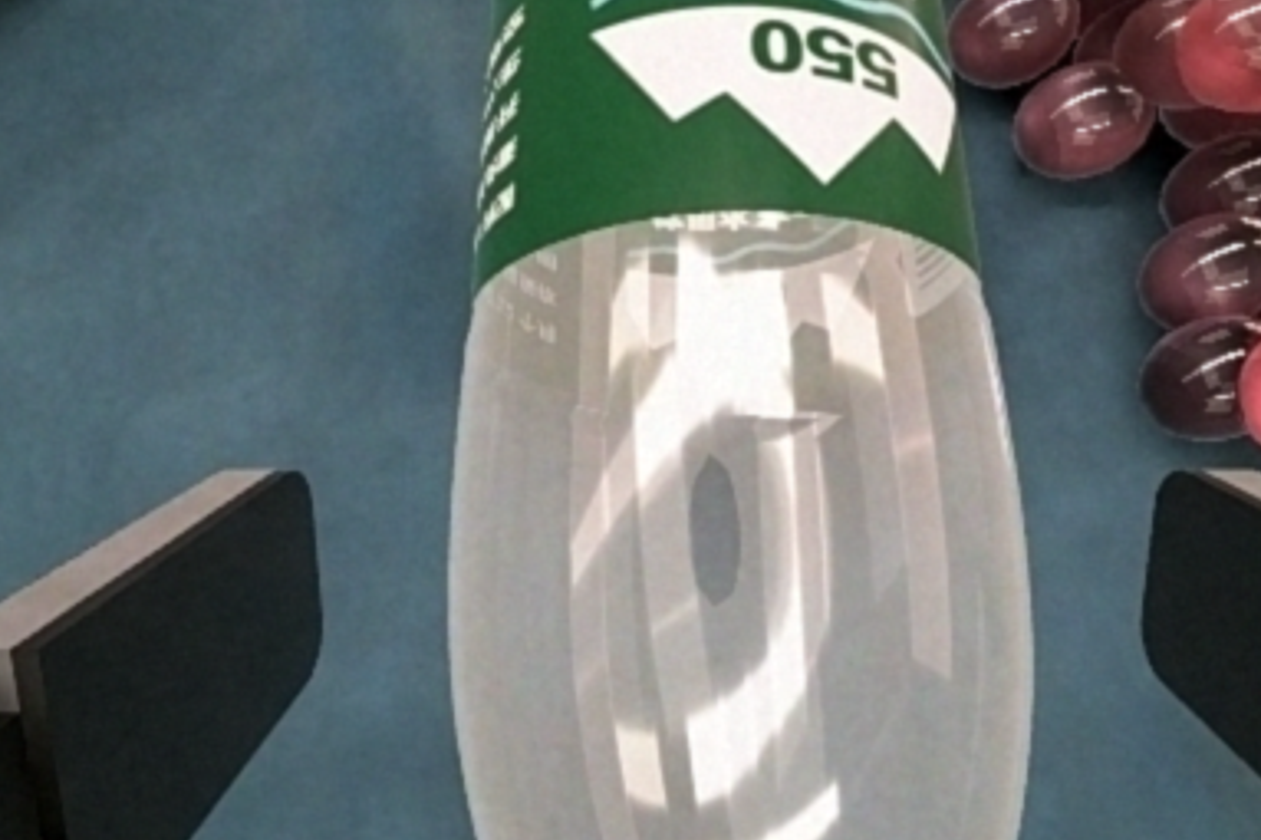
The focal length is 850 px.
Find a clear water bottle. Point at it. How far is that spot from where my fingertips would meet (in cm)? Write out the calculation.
Where the fingertips would meet: pixel (730, 544), depth ≈ 9.3 cm
Clear water bottle: pixel (666, 238), depth ≈ 7.9 cm
Ahead = object depth − fingertip depth = 7.9 − 9.3 = -1.4 cm
Right of the fingertips ≈ -0.7 cm
Down from the fingertips ≈ -3.1 cm
Total distance = √(ahead² + right² + down²) = √((-1.4)² + (-0.7)² + (-3.1)²) = 3.5 cm
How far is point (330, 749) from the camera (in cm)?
12.2
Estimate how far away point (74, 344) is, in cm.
14.3
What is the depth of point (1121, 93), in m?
0.137
